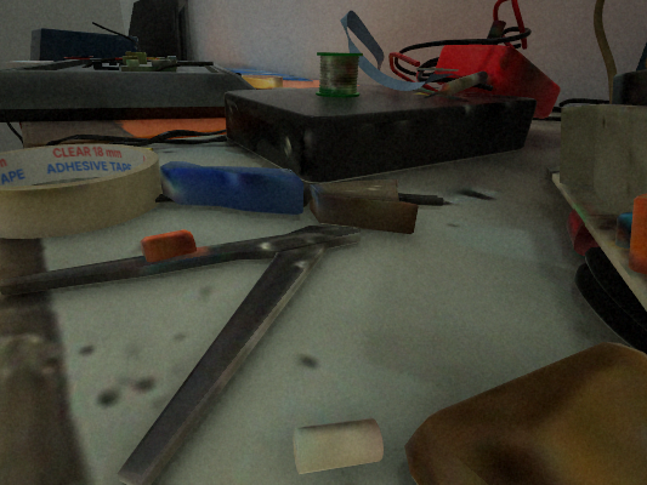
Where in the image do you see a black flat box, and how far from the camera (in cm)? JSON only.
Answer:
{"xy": [299, 144], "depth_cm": 20.5}

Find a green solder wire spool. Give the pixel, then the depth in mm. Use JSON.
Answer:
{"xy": [338, 68], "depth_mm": 266}

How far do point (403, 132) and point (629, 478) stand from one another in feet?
0.672

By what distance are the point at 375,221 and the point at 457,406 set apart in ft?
0.331

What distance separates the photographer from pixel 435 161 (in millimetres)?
255

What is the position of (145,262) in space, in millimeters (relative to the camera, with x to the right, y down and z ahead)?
(-58, 6, 118)

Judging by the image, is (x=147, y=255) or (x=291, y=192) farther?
(x=291, y=192)

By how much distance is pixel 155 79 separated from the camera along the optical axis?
392 millimetres

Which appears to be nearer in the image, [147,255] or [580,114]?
[147,255]

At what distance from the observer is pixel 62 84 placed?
359 mm

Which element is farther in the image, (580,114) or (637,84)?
(580,114)

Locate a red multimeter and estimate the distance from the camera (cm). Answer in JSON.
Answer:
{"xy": [489, 62], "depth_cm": 29.5}

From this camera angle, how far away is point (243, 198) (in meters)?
0.165

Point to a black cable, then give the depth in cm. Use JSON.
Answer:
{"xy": [113, 138], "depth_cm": 26.7}

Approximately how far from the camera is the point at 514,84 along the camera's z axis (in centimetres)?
30.6

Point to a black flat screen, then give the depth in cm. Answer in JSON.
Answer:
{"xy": [52, 100], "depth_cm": 34.6}

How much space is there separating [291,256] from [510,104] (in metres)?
0.233

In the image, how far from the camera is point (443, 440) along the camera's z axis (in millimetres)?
58

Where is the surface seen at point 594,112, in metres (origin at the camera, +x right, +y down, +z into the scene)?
(0.114, -0.055, 0.164)

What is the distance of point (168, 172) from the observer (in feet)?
0.542

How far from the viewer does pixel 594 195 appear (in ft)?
0.555
